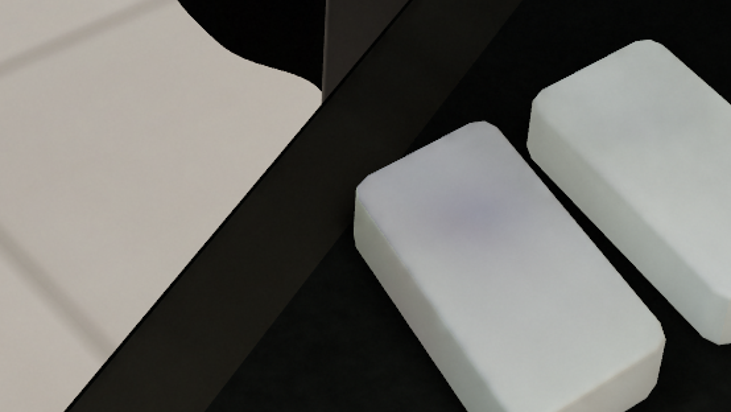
### Distance from camera: which is greater, the spot at pixel [272, 19] or the spot at pixel [379, 156]? Return JSON.
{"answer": "spot at pixel [272, 19]"}

### I'm checking: the small white box at [434, 234] further than 0.48 meters from the camera? Return JSON.
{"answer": false}

### camera to the spot at pixel [172, 329] distance pls
I need it in m. Return JSON.
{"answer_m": 0.347}

### what's the real distance the spot at pixel [302, 288] to the small white box at [434, 234]
I need it in m. Return JSON.
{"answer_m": 0.024}

### How far does the spot at pixel [172, 329] sit from the spot at pixel [242, 256]? I need it in m. Return JSON.
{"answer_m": 0.021}

